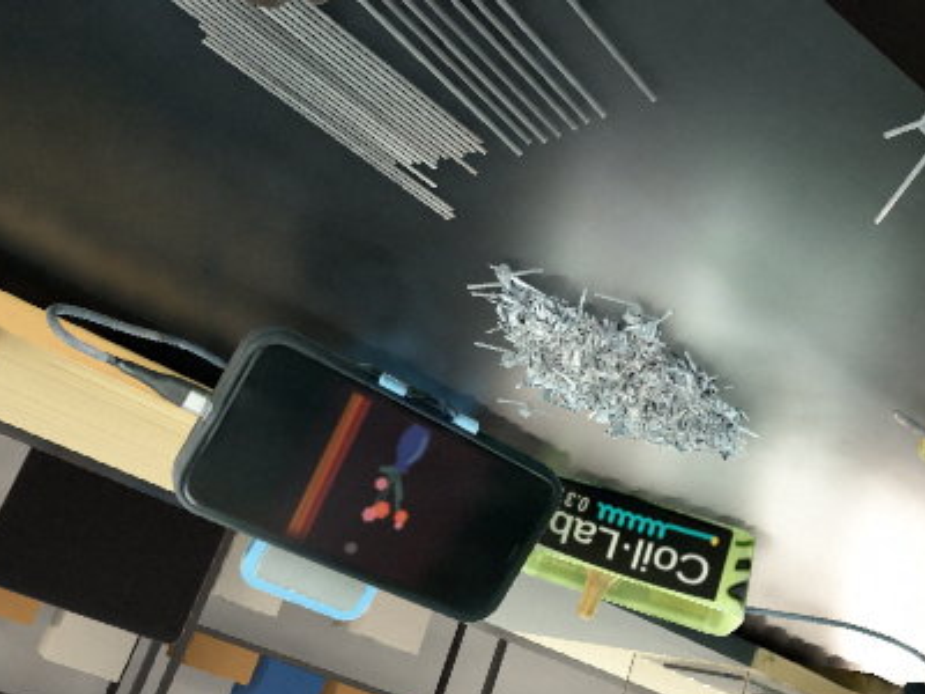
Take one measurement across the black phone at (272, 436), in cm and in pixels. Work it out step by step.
Actual span ~ 18.8 cm
Opposite edges: (106, 353), (524, 562)
Apparent span = sqrt((524 - 106)**2 + (562 - 353)**2) = 467 px
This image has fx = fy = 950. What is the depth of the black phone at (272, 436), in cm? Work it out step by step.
Distance = focal length * actual span / apparent span = 950 * 18.8 / 467 = 38.2 cm
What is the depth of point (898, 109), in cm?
16.4
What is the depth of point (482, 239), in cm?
25.7
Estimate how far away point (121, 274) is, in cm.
38.3
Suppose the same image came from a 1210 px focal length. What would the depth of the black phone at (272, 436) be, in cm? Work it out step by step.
Distance = focal length * actual span / apparent span = 1210 * 18.8 / 467 = 48.7 cm
